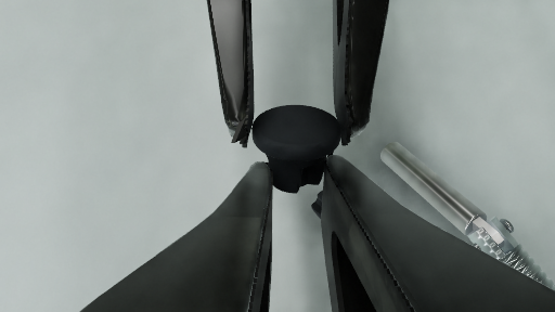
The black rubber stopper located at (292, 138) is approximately 1.7 centimetres in width.
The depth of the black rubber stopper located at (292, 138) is 9.0 centimetres.
